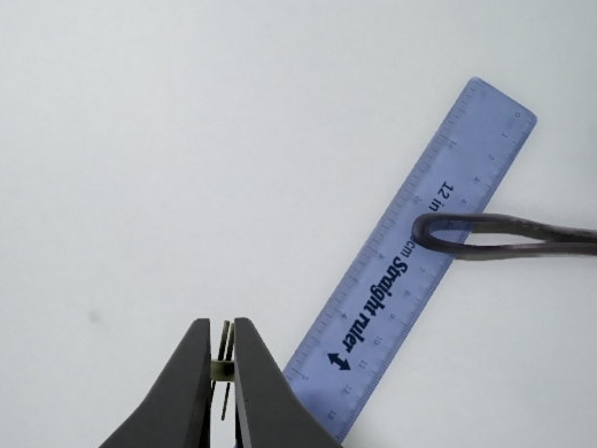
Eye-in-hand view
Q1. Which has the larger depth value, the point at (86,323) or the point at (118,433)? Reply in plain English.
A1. It would be the point at (86,323).

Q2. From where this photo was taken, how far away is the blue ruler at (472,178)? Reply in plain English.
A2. The blue ruler at (472,178) sits about 19.9 cm away.

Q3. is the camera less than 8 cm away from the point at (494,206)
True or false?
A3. False

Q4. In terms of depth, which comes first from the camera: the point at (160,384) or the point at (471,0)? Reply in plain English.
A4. The point at (160,384).

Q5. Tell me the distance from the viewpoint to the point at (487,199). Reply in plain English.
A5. 19.9 cm.

